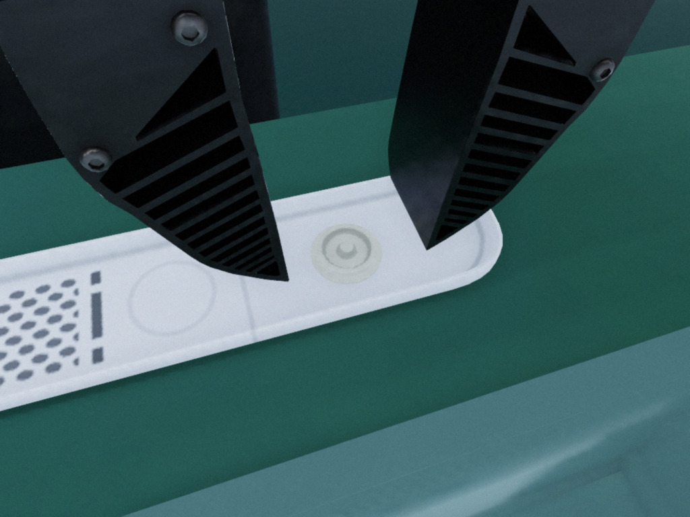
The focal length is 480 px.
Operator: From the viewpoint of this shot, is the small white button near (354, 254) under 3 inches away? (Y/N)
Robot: N
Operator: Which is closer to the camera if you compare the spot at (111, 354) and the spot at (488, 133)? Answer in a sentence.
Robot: The spot at (488, 133) is nearer.
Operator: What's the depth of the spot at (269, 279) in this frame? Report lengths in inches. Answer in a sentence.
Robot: The depth is 3.8 inches.
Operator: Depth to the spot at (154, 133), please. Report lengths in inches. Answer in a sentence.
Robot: Its depth is about 2.4 inches.
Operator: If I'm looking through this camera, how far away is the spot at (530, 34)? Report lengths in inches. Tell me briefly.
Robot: Roughly 2.9 inches from the viewpoint.
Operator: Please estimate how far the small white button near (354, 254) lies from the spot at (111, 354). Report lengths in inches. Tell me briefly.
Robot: Somewhere around 2.4 inches.
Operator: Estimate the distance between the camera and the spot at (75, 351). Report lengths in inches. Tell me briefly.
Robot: 4.2 inches.
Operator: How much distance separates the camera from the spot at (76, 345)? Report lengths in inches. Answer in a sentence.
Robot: I'd estimate 4.3 inches.
